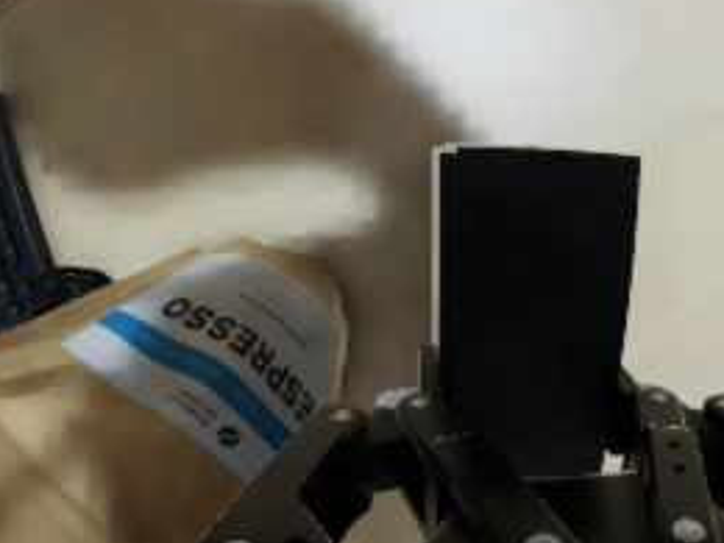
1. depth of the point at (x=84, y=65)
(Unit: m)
About 0.274 m
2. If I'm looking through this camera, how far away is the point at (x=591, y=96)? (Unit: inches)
About 10.0 in
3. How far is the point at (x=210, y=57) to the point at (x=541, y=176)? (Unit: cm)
About 22.4 cm
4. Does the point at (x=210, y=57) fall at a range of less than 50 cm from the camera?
Yes
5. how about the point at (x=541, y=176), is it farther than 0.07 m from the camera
Yes
